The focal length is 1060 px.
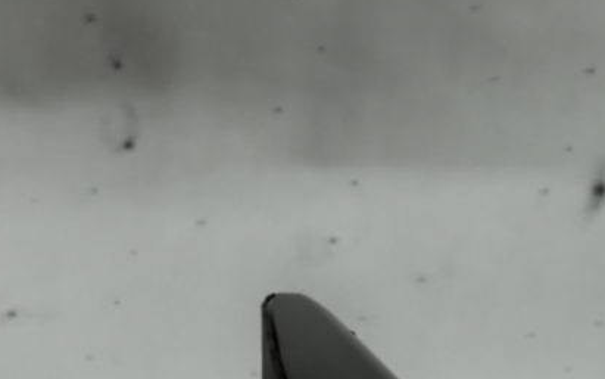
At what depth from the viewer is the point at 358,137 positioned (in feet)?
0.381

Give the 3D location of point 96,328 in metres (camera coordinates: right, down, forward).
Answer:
(-0.025, 0.017, 0.126)

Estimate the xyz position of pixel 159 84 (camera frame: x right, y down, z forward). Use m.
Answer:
(-0.016, -0.012, 0.117)

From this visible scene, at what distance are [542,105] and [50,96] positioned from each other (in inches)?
2.13

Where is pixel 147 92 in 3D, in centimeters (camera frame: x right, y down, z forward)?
(-1.7, -1.1, 11.7)

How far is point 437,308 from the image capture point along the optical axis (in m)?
0.121

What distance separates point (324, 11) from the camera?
11.3 cm

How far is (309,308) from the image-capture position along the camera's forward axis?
85 mm

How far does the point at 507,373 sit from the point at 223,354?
3.3 cm

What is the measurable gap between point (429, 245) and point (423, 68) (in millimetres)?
20

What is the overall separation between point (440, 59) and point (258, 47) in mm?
19

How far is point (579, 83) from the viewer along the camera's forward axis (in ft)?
0.367

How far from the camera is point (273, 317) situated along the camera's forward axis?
82 millimetres

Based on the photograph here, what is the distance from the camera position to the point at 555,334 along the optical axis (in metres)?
0.120

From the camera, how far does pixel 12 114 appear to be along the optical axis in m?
0.120

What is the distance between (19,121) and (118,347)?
1.16 inches

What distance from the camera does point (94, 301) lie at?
126 mm
